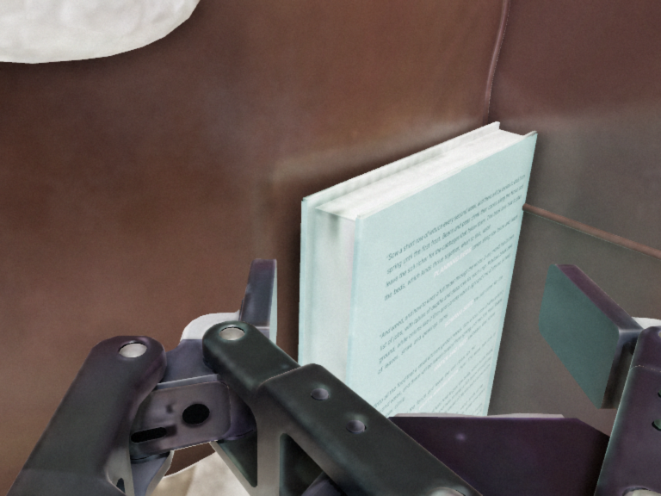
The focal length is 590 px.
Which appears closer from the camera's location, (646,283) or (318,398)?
(318,398)

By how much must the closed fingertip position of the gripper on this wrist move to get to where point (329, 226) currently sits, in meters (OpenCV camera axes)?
(-0.023, -0.016, 0.027)

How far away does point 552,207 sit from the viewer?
30.1 centimetres

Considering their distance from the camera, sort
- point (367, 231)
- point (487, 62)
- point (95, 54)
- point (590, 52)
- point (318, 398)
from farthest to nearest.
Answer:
1. point (487, 62)
2. point (590, 52)
3. point (367, 231)
4. point (95, 54)
5. point (318, 398)

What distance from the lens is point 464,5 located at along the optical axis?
10.16 inches

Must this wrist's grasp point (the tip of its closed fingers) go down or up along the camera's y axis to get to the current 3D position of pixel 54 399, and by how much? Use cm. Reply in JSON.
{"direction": "down", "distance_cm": 3.9}

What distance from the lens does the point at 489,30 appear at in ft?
0.933

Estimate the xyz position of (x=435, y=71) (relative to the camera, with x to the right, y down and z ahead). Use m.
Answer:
(0.045, -0.076, 0.254)

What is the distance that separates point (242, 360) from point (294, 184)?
11.2cm

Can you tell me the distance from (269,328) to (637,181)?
0.208 m

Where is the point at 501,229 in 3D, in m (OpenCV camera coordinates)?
(0.084, -0.009, 0.295)

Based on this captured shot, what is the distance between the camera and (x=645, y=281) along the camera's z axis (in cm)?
27.3

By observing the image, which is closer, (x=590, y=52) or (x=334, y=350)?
(x=334, y=350)

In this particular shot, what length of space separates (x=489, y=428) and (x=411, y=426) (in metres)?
0.013

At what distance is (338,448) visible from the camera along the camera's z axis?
0.083 m

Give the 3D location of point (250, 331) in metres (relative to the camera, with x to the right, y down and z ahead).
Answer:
(-0.016, 0.017, 0.118)

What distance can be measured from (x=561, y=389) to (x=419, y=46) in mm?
200

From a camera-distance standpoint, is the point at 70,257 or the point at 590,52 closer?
the point at 70,257

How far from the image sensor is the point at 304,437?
8.9cm

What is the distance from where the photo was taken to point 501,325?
0.344 meters

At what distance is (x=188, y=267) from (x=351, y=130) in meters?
0.081

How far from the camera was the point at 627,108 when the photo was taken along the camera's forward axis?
261 mm

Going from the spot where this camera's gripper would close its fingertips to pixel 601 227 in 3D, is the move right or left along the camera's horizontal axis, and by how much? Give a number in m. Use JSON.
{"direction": "right", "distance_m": 0.106}

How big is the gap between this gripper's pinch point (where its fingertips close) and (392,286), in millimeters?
43

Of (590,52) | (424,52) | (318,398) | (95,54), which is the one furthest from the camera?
(590,52)

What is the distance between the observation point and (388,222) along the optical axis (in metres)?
0.201

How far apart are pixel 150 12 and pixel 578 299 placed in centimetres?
12.4
